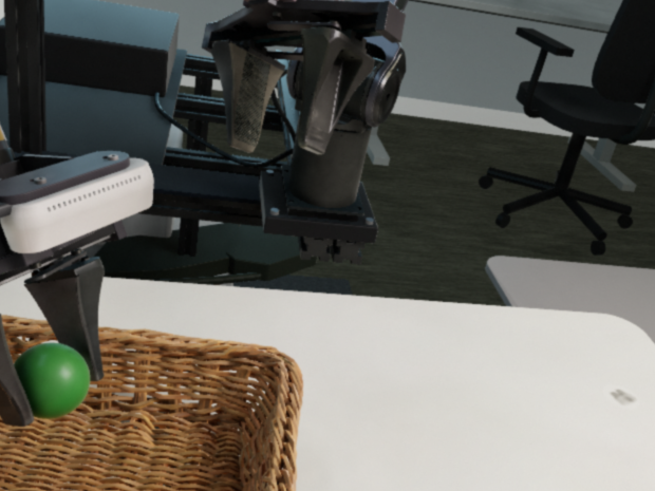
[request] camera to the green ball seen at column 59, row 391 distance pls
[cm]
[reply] 42.9 cm.
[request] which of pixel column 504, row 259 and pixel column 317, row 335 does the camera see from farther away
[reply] Pixel column 504, row 259.
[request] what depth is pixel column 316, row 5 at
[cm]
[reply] 48.3 cm.
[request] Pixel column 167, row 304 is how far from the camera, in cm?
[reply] 70.4 cm.
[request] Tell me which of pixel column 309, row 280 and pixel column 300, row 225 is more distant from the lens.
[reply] Pixel column 309, row 280.
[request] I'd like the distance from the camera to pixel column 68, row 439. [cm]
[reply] 52.2 cm.
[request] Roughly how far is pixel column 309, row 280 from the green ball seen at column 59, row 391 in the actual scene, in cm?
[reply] 182.0 cm.
